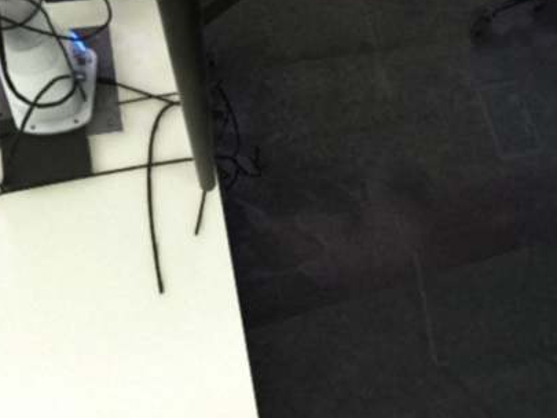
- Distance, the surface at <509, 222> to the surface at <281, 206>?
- They're about 3.1 ft apart.
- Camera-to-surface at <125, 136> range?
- Roughly 3.1 ft.
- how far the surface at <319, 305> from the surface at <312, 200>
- I'd say 1.3 ft.
